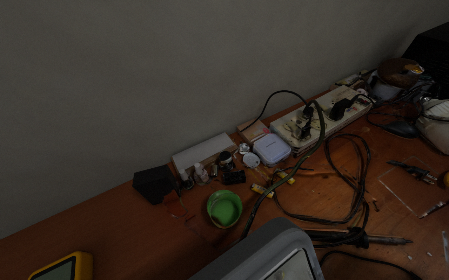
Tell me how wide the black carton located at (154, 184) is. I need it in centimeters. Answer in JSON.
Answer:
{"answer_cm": 7.2}
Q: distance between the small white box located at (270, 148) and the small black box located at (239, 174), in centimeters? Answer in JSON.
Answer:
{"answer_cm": 9.6}
